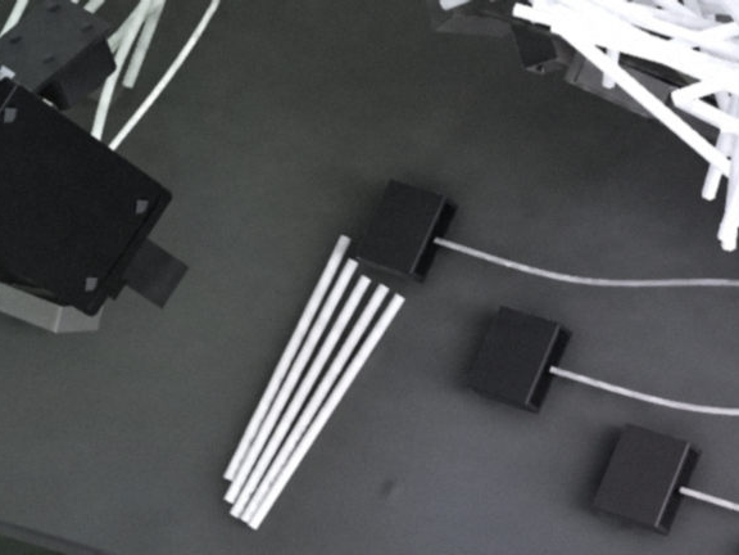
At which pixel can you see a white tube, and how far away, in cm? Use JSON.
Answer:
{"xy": [258, 446], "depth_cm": 121.3}

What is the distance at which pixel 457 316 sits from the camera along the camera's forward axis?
3.924 feet

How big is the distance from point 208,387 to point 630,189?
0.166m

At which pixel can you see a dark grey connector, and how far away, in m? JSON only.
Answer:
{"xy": [393, 234], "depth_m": 1.208}

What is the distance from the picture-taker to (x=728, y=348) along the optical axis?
3.742 feet

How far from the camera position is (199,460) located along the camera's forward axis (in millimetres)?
1227

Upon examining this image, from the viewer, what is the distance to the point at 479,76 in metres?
1.227

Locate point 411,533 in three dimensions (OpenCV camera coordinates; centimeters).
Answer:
(1.4, 8.4, 117.4)

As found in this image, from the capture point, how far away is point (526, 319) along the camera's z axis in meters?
1.170

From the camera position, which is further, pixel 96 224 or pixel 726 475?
pixel 726 475

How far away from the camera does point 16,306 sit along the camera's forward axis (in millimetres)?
1256

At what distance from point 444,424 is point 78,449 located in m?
0.146

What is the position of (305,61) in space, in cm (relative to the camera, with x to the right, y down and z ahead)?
(-2.2, -7.6, 126.7)

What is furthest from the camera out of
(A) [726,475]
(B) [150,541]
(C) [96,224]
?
(B) [150,541]

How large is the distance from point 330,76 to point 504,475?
0.174m

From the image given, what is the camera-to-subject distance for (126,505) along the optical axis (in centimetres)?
123.6

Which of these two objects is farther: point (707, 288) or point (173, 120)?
point (173, 120)

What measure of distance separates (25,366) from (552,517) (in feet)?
0.746

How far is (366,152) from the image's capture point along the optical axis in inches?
48.79
